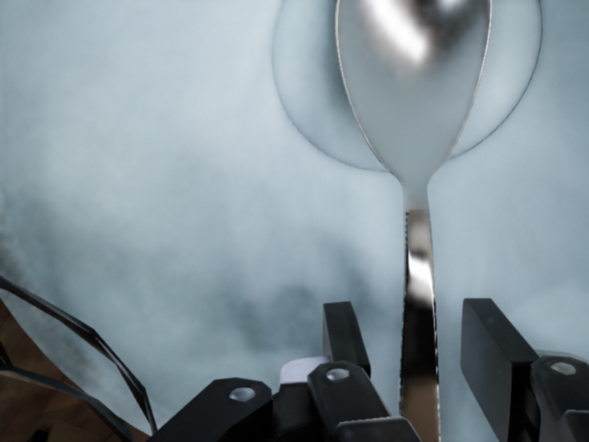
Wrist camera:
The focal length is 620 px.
Input: Could you work out how far sideways the hand needs to shift to line up with the spoon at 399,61 in centimetres?
Output: left 0.1 cm
Input: Tell me whether the surface at 214,143 sits left of the fingers.
(A) No
(B) Yes
Output: B
Input: How far off are the gripper fingertips from the surface at 215,267?
(A) 3.2 cm
(B) 5.5 cm
(C) 1.0 cm
(D) 1.8 cm
Output: B
Input: In this image, is the surface at 222,88 less than 20 cm from the tips of the fingers?
(A) Yes
(B) No
Output: A
Input: Tool tip moves 3.2 cm along its heading. Still short of the spoon afterwards?
(A) No
(B) Yes
Output: A
